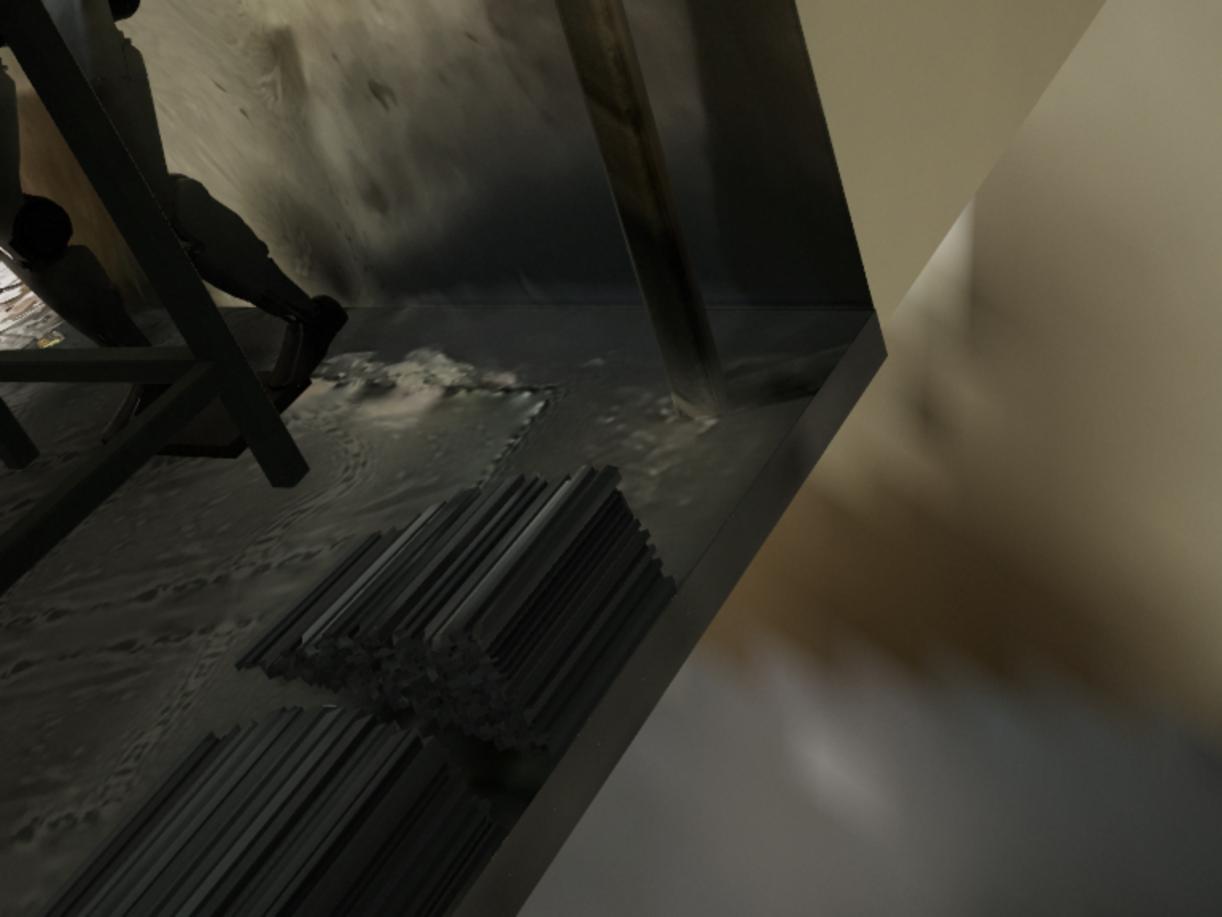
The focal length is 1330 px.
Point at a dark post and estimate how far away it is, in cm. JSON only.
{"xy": [632, 134], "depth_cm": 146.3}
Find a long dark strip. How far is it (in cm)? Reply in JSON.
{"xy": [258, 755], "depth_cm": 122.5}
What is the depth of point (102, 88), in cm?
172.9
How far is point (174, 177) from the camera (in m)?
1.861
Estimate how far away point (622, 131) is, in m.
1.465
